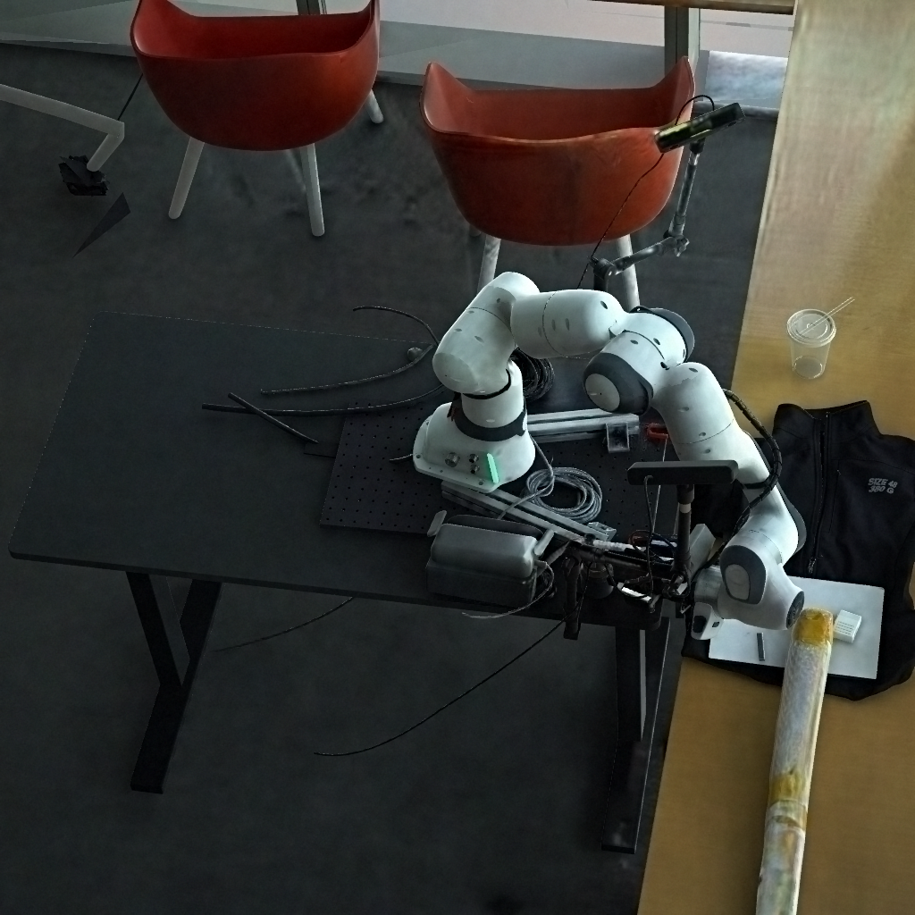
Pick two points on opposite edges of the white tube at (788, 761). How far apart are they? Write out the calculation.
Actual size ≈ 7.0 cm
Edge pixels: (772, 759), (813, 765)
Apparent size = √((813 − 772)² + (765 − 759)²) = 41 px
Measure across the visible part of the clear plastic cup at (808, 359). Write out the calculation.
Actual size ≈ 6.8 cm
Edge pixels: (791, 359), (826, 360)
Apparent size = √((826 − 791)² + (360 − 359)²) = 35 px
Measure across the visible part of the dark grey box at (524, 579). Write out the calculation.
Actual size ≈ 16.0 cm
Edge pixels: (519, 610), (533, 526)
Apparent size = √((533 − 519)² + (610 − 526)²) = 85 px
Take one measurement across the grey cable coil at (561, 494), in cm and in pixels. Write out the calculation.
Actual size ≈ 14.7 cm
Edge pixels: (526, 481), (600, 510)
Apparent size = √((600 − 526)² + (510 − 481)²) = 79 px
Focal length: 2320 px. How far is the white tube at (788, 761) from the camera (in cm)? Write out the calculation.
Depth = focal length × actual size ÷ apparent size = 2320 × 7.0 ÷ 41 = 396.1 cm
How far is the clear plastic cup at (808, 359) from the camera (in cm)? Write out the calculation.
Depth = focal length × actual size ÷ apparent size = 2320 × 6.8 ÷ 35 = 450.7 cm
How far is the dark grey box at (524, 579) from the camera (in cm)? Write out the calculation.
Depth = focal length × actual size ÷ apparent size = 2320 × 16.0 ÷ 85 = 436.7 cm
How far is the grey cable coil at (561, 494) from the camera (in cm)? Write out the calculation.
Depth = focal length × actual size ÷ apparent size = 2320 × 14.7 ÷ 79 = 431.7 cm
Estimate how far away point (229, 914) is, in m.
4.781
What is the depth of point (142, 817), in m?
4.941
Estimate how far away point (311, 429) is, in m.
4.446
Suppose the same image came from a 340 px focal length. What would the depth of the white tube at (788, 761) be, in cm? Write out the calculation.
Depth = focal length × actual size ÷ apparent size = 340 × 7.0 ÷ 41 = 58.0 cm
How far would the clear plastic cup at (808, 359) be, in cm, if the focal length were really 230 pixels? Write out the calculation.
Depth = focal length × actual size ÷ apparent size = 230 × 6.8 ÷ 35 = 44.7 cm
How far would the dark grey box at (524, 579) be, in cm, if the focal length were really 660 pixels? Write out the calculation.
Depth = focal length × actual size ÷ apparent size = 660 × 16.0 ÷ 85 = 124.2 cm
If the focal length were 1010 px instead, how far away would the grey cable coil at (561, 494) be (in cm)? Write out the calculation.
Depth = focal length × actual size ÷ apparent size = 1010 × 14.7 ÷ 79 = 187.9 cm
